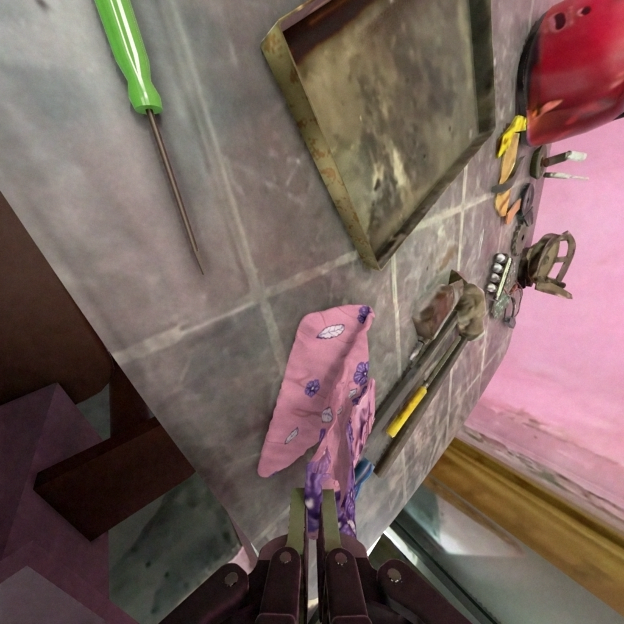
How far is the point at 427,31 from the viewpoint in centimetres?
19.2

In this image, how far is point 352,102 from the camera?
165mm

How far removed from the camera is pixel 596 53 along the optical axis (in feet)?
0.86

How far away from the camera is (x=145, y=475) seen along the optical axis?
0.27 meters

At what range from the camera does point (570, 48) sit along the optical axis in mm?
270

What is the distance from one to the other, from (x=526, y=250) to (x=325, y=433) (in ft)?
1.89

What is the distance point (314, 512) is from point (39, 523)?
0.25 metres

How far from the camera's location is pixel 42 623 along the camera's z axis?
0.12m

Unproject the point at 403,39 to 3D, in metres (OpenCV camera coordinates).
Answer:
(0.065, -0.195, 0.179)

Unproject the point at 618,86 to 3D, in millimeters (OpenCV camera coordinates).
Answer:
(329, -242, 268)

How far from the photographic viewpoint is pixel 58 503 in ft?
0.75

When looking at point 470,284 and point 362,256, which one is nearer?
point 362,256

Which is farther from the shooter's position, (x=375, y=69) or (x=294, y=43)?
(x=375, y=69)

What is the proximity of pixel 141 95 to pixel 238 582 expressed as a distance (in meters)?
0.18

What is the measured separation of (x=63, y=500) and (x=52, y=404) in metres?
0.14

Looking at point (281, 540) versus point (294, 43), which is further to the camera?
point (294, 43)

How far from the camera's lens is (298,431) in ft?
0.65

